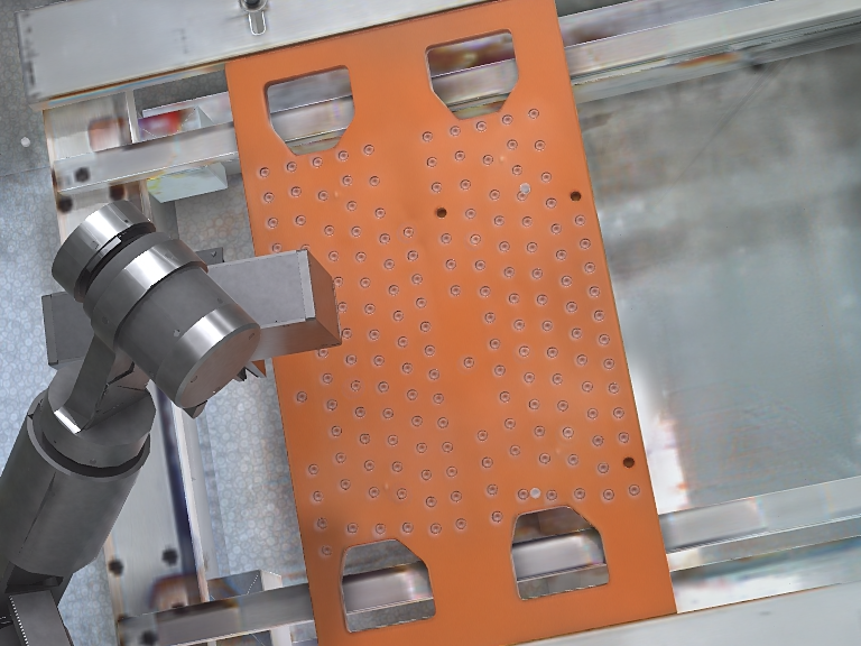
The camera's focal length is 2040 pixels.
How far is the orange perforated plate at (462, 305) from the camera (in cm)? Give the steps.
True size ≈ 24.2 cm
Opposite edges: (273, 369), (615, 301)
Size in pixels = sqrt((615 - 273)^2 + (369 - 301)^2) = 349 px
Distance from the camera = focal length * true size / size in pixels = 2040 * 24.2 / 349 = 141.5 cm
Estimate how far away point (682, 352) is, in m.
1.545
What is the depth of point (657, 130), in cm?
158.2
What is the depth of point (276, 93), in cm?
158.9
